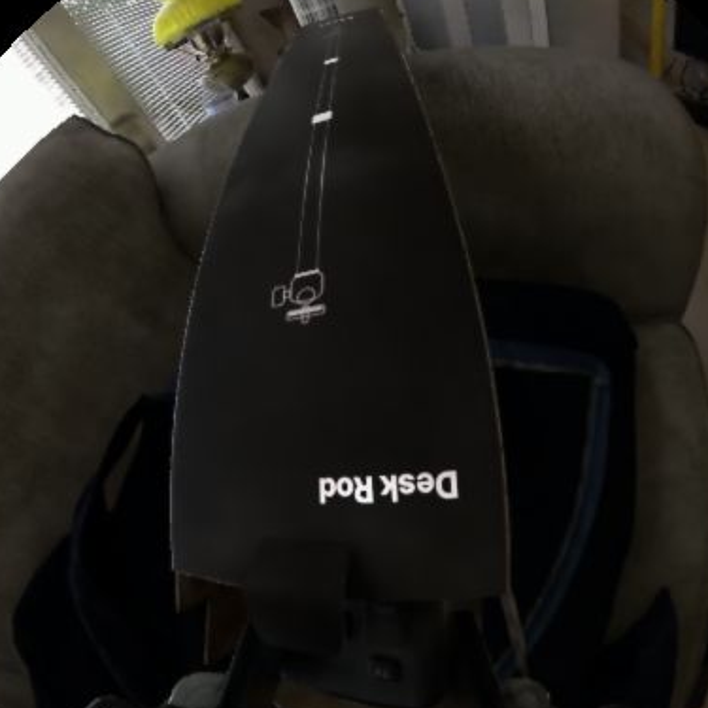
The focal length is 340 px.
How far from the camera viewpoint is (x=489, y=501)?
59 millimetres

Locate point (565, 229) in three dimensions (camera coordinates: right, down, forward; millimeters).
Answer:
(188, -117, 253)

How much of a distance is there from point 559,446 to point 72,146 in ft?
1.74

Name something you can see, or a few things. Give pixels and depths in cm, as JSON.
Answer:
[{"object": "lamp", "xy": [229, 68], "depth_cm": 52.6}, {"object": "long dark box", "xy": [282, 374], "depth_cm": 8.2}]

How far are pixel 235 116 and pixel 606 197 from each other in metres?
0.40

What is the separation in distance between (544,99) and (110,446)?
0.38 m

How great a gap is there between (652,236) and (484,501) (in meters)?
0.34

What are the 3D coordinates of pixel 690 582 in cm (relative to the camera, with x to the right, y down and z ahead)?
(31.3, 20.2, 14.8)

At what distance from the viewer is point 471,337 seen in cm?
7.2

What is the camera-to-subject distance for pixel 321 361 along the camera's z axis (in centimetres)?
8.0

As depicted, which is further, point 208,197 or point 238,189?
point 208,197

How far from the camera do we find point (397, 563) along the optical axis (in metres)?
0.06

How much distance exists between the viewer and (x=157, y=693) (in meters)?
0.08

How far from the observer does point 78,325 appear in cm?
22.6

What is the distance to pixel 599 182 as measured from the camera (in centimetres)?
21.8

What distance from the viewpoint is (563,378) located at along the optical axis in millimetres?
165

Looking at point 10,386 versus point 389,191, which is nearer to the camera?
point 389,191

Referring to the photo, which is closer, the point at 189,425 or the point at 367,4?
the point at 189,425
